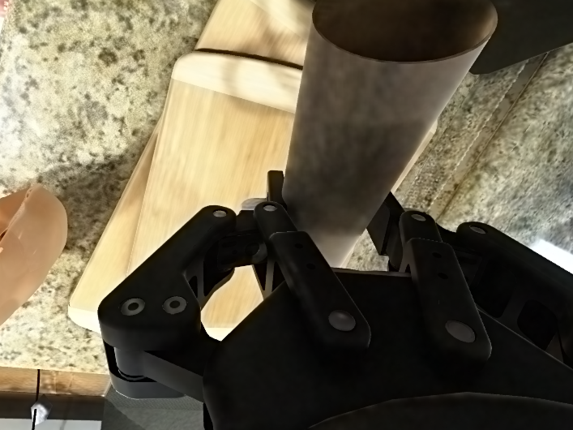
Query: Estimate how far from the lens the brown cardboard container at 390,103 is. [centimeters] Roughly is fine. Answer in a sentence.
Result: In camera coordinates, the brown cardboard container at 390,103 has a depth of 8 centimetres.
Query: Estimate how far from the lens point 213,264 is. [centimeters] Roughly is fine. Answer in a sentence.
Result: In camera coordinates, point 213,264 has a depth of 12 centimetres.
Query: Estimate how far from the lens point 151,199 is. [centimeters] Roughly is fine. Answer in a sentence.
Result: In camera coordinates, point 151,199 has a depth of 32 centimetres.
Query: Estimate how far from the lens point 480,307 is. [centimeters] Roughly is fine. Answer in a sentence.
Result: In camera coordinates, point 480,307 has a depth of 13 centimetres.
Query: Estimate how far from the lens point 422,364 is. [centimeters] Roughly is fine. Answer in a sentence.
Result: In camera coordinates, point 422,364 has a depth of 8 centimetres.
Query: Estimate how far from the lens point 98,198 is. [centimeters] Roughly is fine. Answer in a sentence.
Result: In camera coordinates, point 98,198 has a depth of 33 centimetres.
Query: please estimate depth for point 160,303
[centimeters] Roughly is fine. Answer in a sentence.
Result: The camera depth at point 160,303 is 8 centimetres.
